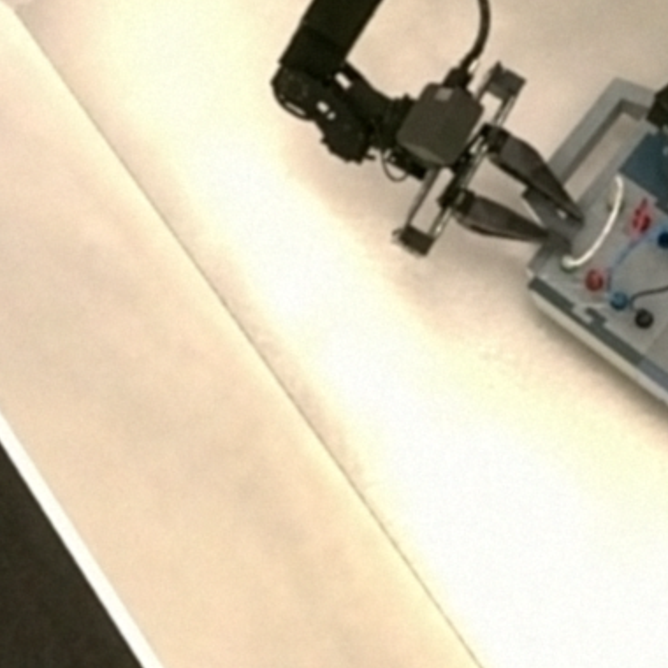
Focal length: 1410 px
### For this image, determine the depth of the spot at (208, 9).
About 123.0cm from the camera.

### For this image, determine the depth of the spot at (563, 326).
About 109.1cm from the camera.

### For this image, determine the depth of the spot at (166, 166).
About 121.2cm from the camera.

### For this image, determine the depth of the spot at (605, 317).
About 101.2cm from the camera.

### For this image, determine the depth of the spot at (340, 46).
About 96.7cm from the camera.

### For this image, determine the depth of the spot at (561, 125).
About 113.6cm from the camera.

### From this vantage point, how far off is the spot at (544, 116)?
It's about 114.1cm away.

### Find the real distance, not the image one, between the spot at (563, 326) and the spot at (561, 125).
I get 17.1cm.

